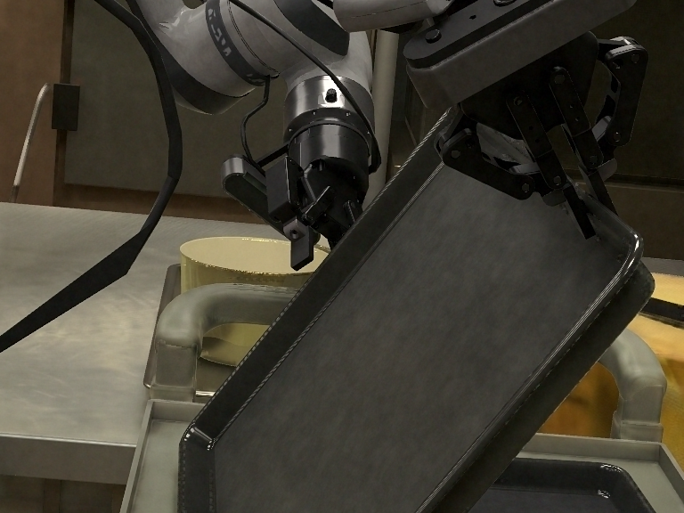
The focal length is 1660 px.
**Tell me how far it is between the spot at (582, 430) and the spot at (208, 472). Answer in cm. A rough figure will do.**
About 56 centimeters.

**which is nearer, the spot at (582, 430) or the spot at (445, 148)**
The spot at (445, 148).

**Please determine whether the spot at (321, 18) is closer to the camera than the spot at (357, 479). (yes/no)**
No.

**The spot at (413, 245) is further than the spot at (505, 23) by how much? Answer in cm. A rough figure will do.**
About 51 centimeters.

